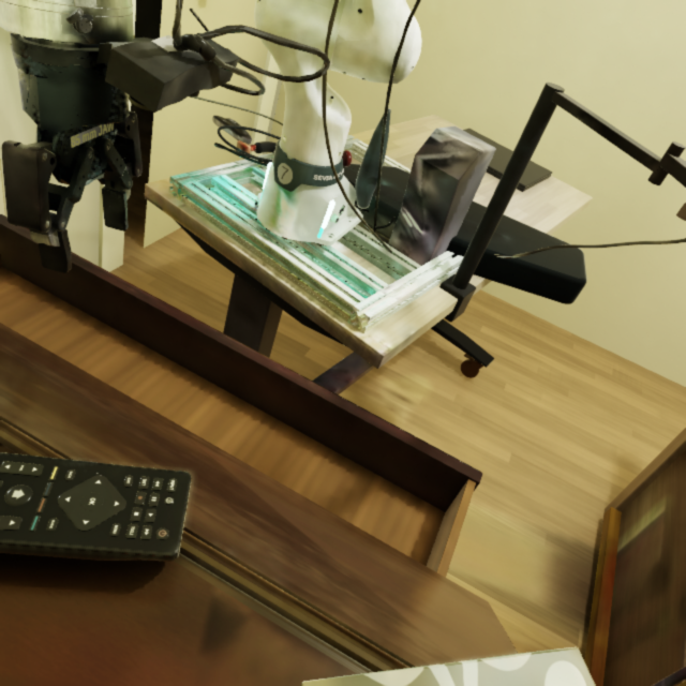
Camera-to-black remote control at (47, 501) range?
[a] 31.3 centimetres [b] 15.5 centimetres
[a]
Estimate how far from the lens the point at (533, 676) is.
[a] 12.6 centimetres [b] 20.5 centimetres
[b]
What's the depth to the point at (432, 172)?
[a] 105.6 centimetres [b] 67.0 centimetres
[a]
